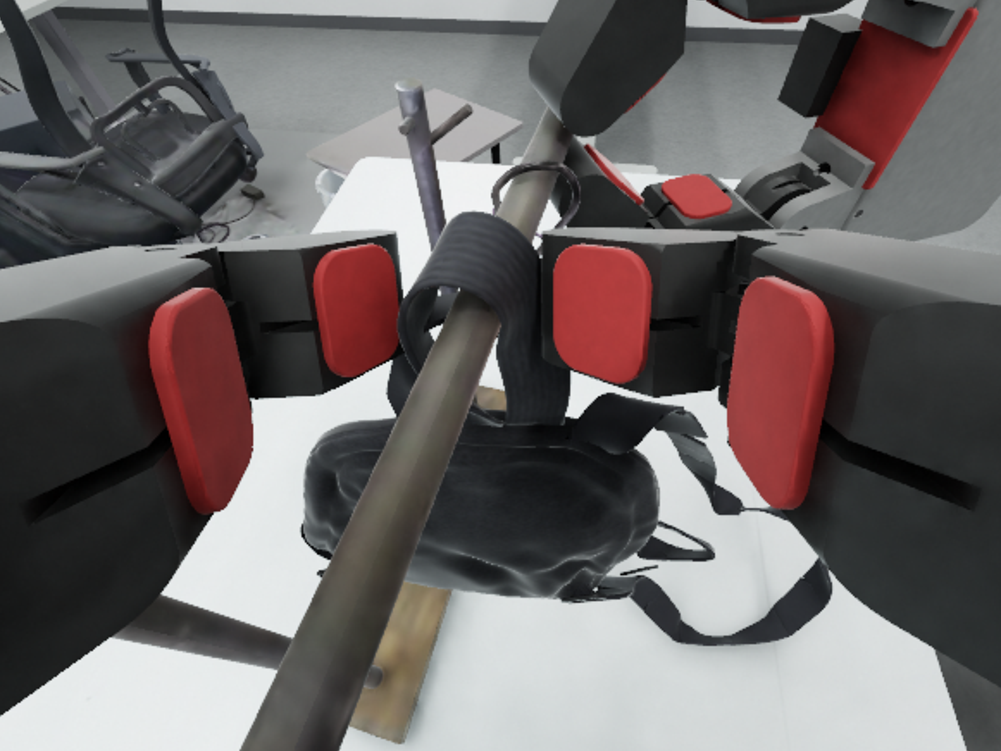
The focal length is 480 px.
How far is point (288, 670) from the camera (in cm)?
8.2
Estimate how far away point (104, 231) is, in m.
1.214
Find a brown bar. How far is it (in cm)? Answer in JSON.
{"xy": [388, 531], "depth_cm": 9.6}
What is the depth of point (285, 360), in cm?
12.1
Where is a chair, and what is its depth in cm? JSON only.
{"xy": [83, 50], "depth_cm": 105.9}
